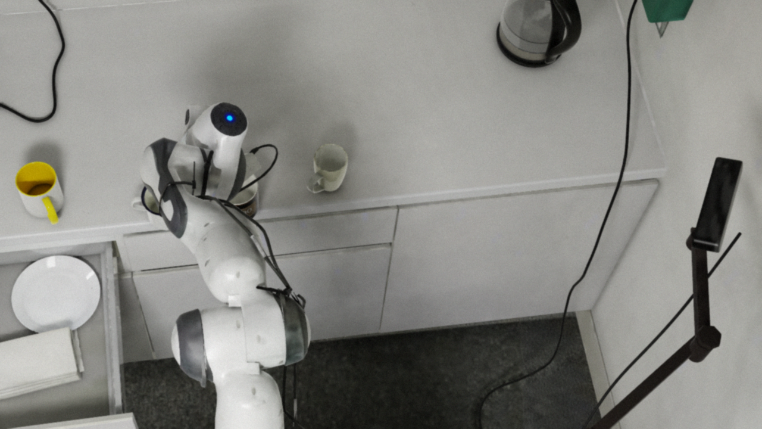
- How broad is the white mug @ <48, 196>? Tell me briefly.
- The physical width of the white mug @ <48, 196> comes out to 0.08 m.
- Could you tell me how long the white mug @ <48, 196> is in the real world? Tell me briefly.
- The true length of the white mug @ <48, 196>, not its pixel size, is 0.13 m.
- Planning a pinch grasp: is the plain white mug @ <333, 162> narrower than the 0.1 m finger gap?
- Yes.
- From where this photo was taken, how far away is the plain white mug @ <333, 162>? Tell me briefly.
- The plain white mug @ <333, 162> appears at a camera distance of 2.55 m.
